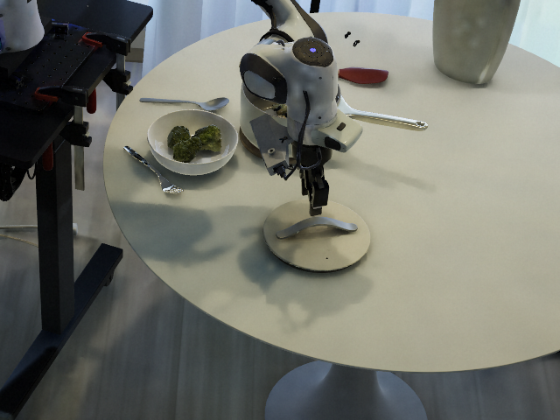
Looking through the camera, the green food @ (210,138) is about 2.87 m away.
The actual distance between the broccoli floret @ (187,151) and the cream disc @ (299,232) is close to 0.29 m.
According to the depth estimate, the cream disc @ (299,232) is 2.72 m from the camera.
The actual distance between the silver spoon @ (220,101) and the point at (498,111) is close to 0.59 m.
